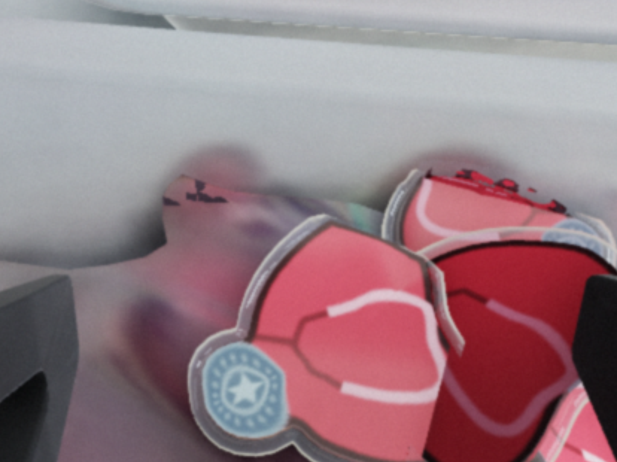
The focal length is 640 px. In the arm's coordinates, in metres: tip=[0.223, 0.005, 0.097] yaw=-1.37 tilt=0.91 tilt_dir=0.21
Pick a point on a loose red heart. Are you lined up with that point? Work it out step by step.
Loose red heart: at (331, 373)
Going straight down, the gripper lands at: (308, 373)
Error right in the image: about 0.005 m
Error up in the image: about 0.000 m
Image right, in the arm's axes = (cos(yaw), sin(yaw)) = (cos(-1.37), sin(-1.37)) = (0.199, -0.980)
Image up, in the arm's axes = (-sin(yaw), cos(yaw)) = (0.980, 0.199)
Move = error right * image right + error up * image up = 0.005 * (0.199, -0.980) + 0.000 * (0.980, 0.199) = (0.001, -0.005) m
Target = tip + move = (0.223, 0.005) + (0.001, -0.005) = (0.224, 0.000) m
Distance to move = sqrt(0.001^2 + (-0.005)^2) = 0.005 m
Lined up (within 0.02 m)? 0.005 < 0.02, so yes
